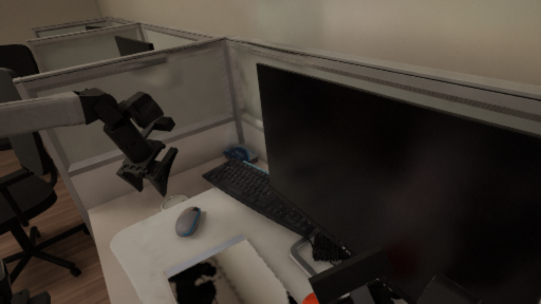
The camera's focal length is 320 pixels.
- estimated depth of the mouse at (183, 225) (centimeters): 80.4
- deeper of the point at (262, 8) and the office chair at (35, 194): office chair at (35, 194)
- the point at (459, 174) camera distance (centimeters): 35.6
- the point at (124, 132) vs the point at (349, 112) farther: point at (124, 132)
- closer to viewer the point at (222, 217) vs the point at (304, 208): point at (304, 208)
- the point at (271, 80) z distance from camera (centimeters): 63.4
